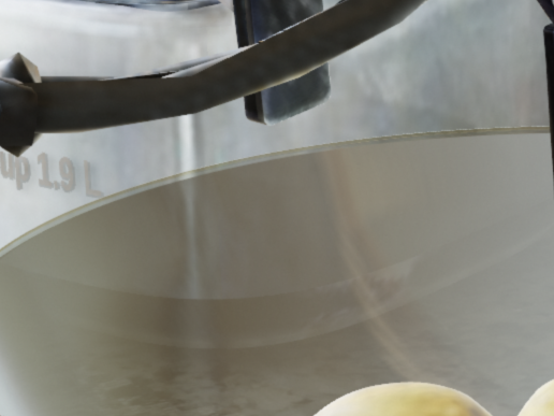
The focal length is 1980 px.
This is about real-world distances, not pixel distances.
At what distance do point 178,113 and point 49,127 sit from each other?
0.015 metres

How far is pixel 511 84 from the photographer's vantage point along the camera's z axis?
28.46 inches

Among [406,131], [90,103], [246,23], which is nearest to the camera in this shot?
[90,103]

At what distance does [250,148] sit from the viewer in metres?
0.649

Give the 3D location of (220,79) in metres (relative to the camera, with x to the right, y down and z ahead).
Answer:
(-0.006, -0.015, 0.227)

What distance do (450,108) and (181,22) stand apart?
0.364ft

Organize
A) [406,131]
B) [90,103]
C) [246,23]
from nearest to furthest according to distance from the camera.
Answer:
1. [90,103]
2. [246,23]
3. [406,131]

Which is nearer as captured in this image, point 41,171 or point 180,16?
point 180,16

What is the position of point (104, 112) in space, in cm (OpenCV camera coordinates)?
(-1.9, -1.1, 22.3)

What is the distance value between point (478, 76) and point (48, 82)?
0.491 m

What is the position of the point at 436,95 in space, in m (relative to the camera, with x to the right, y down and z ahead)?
(0.055, -0.039, 0.691)

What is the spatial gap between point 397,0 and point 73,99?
4.0cm

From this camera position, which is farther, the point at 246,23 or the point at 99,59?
the point at 99,59

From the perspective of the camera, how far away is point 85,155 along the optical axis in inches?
26.33

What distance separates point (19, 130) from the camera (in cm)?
21.9

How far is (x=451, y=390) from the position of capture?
1.553ft

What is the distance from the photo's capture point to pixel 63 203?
2.236 feet

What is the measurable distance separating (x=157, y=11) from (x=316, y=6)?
0.655 ft

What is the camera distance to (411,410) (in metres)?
0.463

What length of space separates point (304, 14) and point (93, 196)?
0.233 metres

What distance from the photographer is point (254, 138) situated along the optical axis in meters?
0.648

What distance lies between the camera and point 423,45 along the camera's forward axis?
0.681m

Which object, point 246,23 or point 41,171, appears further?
point 41,171
